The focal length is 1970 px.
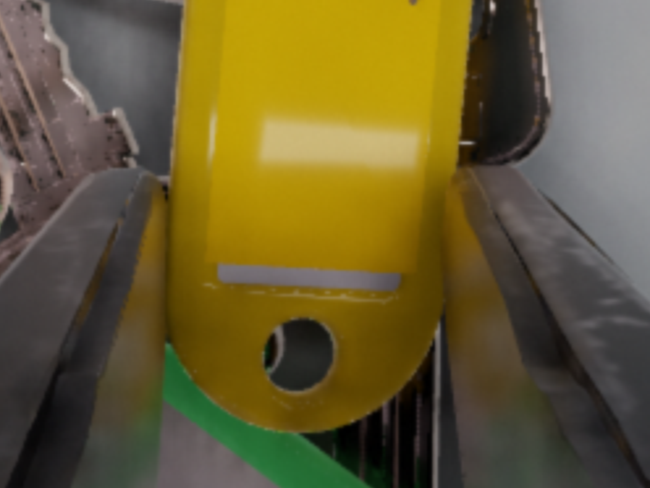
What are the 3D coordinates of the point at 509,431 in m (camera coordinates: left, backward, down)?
(-0.011, -0.113, 0.011)

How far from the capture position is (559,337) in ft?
0.345

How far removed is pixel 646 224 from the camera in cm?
14.9

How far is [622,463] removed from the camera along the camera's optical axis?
0.088 m

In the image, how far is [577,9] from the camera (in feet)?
0.493

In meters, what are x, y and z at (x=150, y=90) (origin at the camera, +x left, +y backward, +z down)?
(0.014, -0.161, -0.013)

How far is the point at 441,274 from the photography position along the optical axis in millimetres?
148

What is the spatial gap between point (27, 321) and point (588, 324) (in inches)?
1.19

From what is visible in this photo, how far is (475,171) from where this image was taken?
140 mm

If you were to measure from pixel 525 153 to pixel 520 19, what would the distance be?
0.033 feet

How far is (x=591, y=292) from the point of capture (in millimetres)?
110

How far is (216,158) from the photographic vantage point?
14.3 centimetres

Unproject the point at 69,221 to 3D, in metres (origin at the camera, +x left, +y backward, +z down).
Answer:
(0.017, -0.128, -0.001)

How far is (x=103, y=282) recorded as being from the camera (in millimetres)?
118
